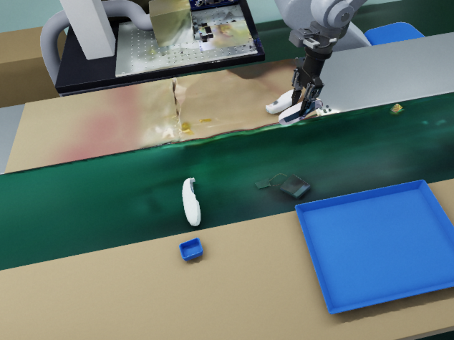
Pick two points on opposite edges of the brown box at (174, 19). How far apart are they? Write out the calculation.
True size ~ 14.3 cm
Opposite edges: (151, 24), (191, 17)
Apparent size = sqrt((191 - 151)**2 + (24 - 17)**2) = 41 px
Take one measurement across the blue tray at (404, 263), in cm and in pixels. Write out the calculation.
True size ~ 26.4 cm
Opposite edges: (377, 188), (402, 298)
Apparent size = sqrt((402 - 377)**2 + (298 - 188)**2) = 113 px
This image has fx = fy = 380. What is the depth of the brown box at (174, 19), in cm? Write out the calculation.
Depth = focal length * true size / apparent size = 380 * 14.3 / 41 = 132.5 cm
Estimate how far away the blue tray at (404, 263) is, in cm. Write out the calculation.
Depth = focal length * true size / apparent size = 380 * 26.4 / 113 = 88.8 cm
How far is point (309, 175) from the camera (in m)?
1.021
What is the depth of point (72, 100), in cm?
126.9
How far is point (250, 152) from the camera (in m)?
1.086
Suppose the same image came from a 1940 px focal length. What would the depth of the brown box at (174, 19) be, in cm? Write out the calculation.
Depth = focal length * true size / apparent size = 1940 * 14.3 / 41 = 676.6 cm
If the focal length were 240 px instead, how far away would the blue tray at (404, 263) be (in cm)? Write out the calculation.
Depth = focal length * true size / apparent size = 240 * 26.4 / 113 = 56.1 cm
